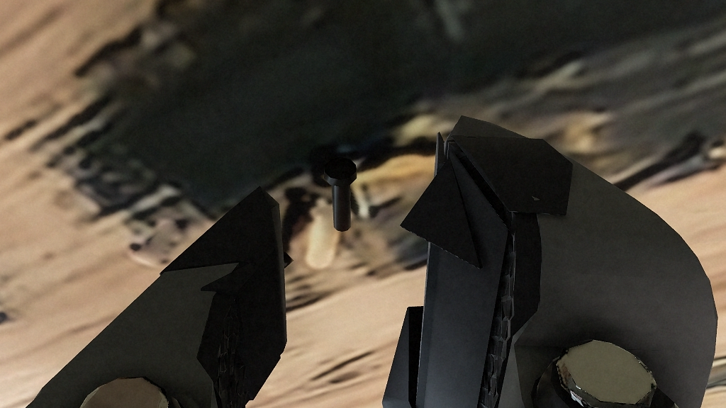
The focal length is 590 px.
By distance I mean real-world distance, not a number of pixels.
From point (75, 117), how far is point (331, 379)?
0.330ft

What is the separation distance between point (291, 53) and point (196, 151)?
0.094 feet

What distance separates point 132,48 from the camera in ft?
0.324

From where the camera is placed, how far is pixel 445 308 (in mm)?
81

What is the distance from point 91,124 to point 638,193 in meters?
0.108

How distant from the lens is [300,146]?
11.3cm

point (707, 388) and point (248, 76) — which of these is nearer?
point (248, 76)

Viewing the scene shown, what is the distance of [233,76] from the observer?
4.02 inches

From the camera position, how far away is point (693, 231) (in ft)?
0.422

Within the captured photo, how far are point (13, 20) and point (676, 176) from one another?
0.124 m

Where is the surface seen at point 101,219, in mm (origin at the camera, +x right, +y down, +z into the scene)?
(-56, 3, 126)

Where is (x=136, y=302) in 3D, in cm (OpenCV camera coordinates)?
(-2.8, 1.2, 7.4)

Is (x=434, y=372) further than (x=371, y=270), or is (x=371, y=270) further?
(x=371, y=270)

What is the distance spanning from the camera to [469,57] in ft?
0.327

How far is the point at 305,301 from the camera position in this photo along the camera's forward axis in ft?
0.476

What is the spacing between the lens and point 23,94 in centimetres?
10.5

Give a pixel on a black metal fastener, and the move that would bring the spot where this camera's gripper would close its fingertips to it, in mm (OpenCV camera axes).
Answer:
(344, 175), offset (0, -11, 4)

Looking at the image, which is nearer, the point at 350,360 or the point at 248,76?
the point at 248,76
